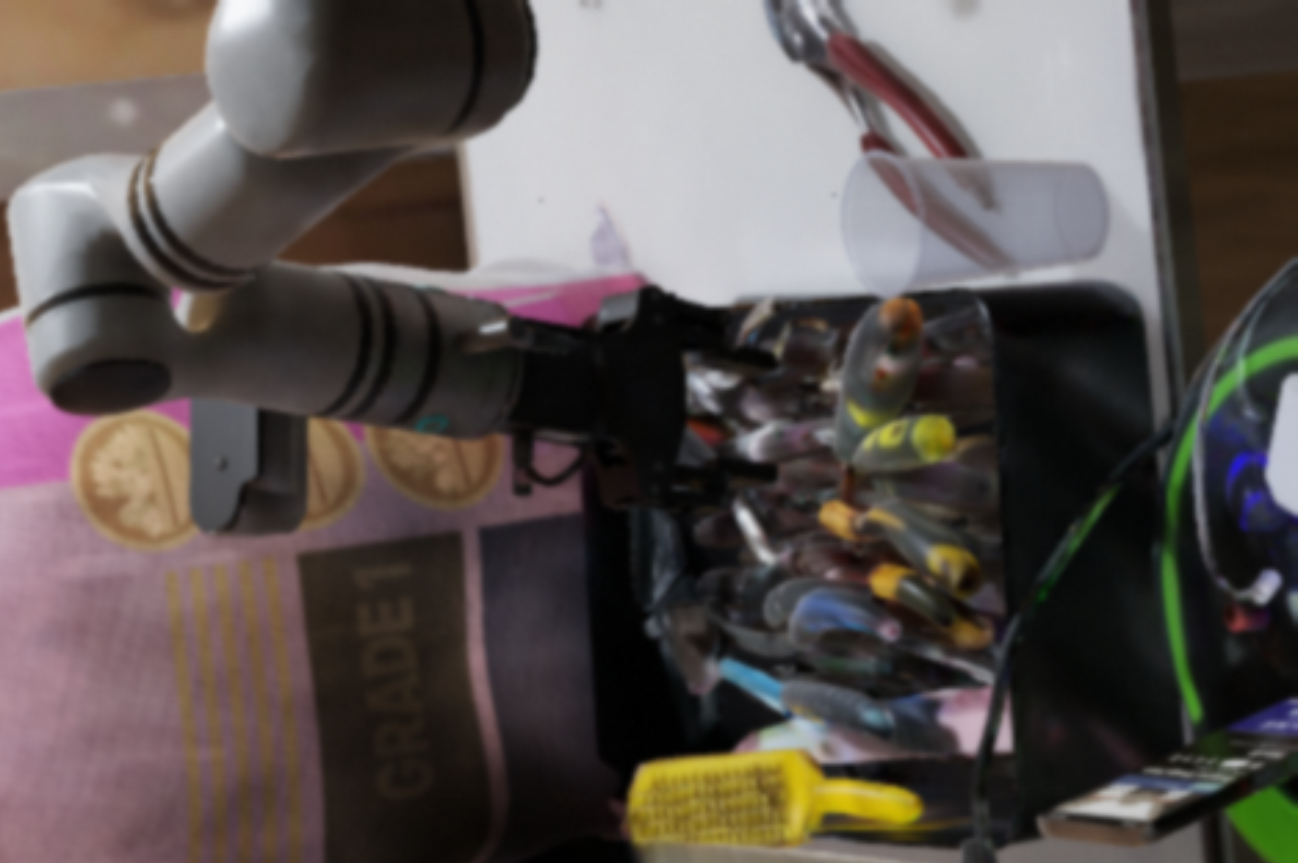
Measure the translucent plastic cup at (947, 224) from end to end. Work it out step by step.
Real span ≈ 11.3 cm
Edge pixels: (842, 224), (1109, 224)
Apparent span = 1109 - 842 = 267 px
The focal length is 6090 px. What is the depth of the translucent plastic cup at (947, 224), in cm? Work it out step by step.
Distance = focal length × real span / apparent span = 6090 × 11.3 / 267 = 257.7 cm
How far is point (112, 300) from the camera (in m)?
2.258
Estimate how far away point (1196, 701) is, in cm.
251.2
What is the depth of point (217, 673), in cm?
272.0
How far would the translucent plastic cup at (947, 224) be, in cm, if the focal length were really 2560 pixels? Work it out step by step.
Distance = focal length × real span / apparent span = 2560 × 11.3 / 267 = 108.3 cm
